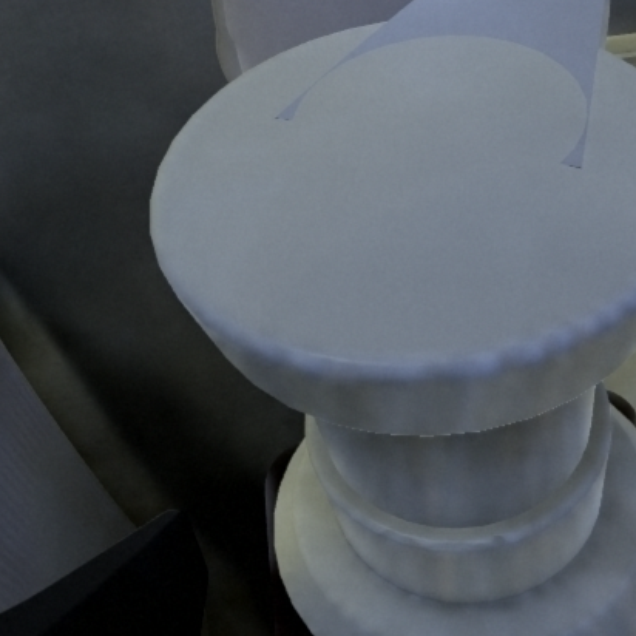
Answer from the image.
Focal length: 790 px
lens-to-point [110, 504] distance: 367 millimeters
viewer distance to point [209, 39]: 225 millimeters
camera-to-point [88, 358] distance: 332 millimeters
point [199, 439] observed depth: 383 millimeters
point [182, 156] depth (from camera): 48 millimeters
